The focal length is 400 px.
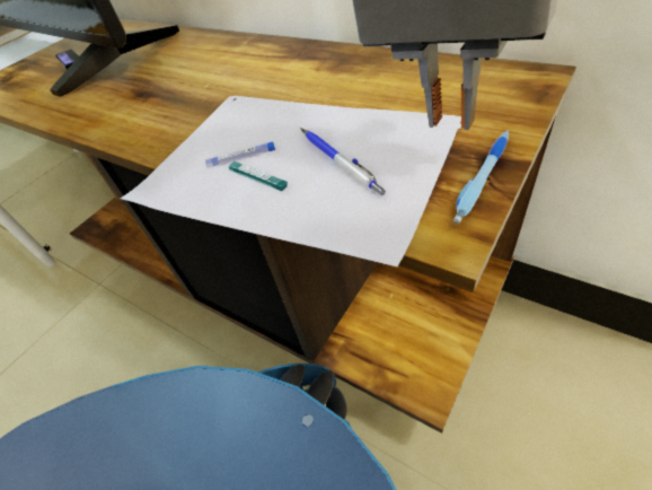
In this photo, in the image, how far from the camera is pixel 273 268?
1.545 feet

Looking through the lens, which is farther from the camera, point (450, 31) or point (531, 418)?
point (531, 418)

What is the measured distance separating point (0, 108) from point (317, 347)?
2.019ft

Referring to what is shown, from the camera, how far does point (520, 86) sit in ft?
1.493

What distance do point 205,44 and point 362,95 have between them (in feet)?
1.138

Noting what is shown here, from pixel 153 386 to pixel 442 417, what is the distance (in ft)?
1.249

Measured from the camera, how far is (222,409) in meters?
0.441

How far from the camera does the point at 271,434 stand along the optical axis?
1.362 feet

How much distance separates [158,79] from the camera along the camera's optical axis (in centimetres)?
61.5

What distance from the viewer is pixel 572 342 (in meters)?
0.701

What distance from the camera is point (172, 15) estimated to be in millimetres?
772

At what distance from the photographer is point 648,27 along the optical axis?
413 millimetres

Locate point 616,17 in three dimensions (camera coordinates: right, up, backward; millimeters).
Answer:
(302, 236, -421)

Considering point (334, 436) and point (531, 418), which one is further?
point (531, 418)

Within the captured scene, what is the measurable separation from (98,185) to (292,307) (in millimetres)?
1017

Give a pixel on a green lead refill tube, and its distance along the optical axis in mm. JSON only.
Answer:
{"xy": [245, 171], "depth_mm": 411}

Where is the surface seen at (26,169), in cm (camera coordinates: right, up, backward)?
(-102.2, 25.5, -138.2)

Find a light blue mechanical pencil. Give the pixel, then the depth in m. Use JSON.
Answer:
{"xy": [472, 187], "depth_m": 0.340}
